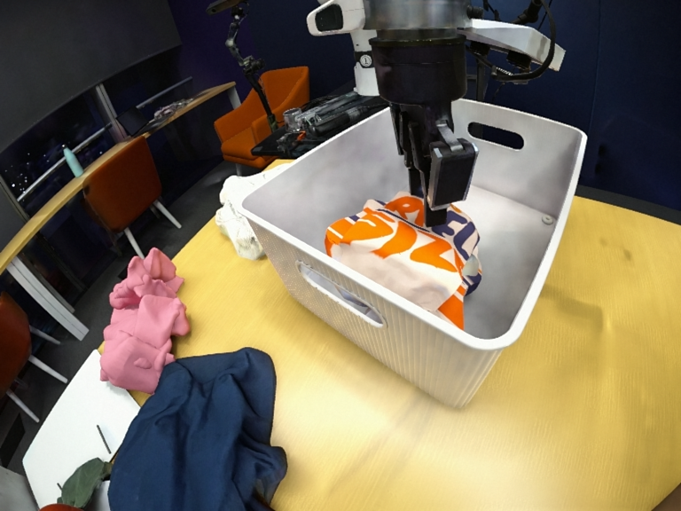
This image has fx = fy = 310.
<question>Camera-wise, the spot at pixel (590, 294) or the chair at (14, 336), which is closer? Format: JSON</question>
<answer>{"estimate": "spot at pixel (590, 294)"}</answer>
<question>Where along the depth axis is the pink cloth at (149, 305), counting from the camera, in inches? Format: JSON</question>
<answer>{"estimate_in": 14.5}</answer>
<question>Which one is more in the foreground, the spot at pixel (521, 267) or the spot at pixel (473, 190)? Format: JSON</question>
<answer>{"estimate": "spot at pixel (521, 267)"}</answer>
